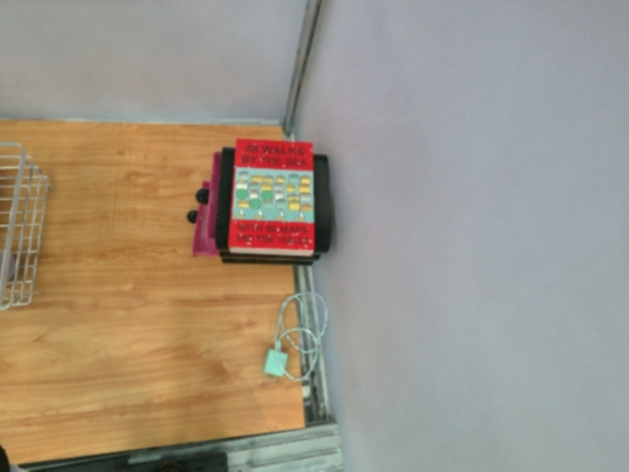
(1) Planning a pinch grasp on the red book at (286, 170): how wide is it, in m?
Solution: 0.133
(2) which one closer to camera, the red book at (286, 170) or the white dish rack?
Solution: red book
